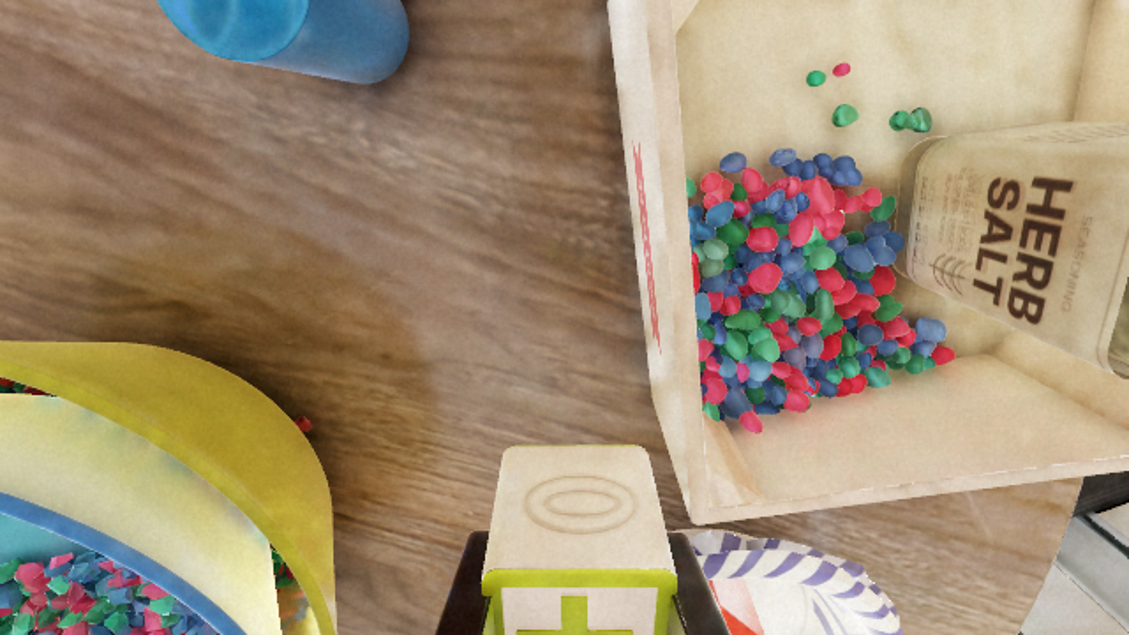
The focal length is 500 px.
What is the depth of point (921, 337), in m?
0.16
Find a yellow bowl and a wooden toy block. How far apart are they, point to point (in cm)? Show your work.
Yellow bowl: pixel (171, 411), depth: about 12.7 cm
Wooden toy block: pixel (568, 565), depth: about 7.6 cm
Offset in the image plane: about 10.0 cm
Depth offset = 12.7 - 7.6 = 5.1 cm
Distance = sqrt(offset in the image plane^2 + depth offset^2) = sqrt(10.0^2 + 5.1^2) = 11.2 cm
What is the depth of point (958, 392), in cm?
15.5
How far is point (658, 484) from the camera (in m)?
0.20
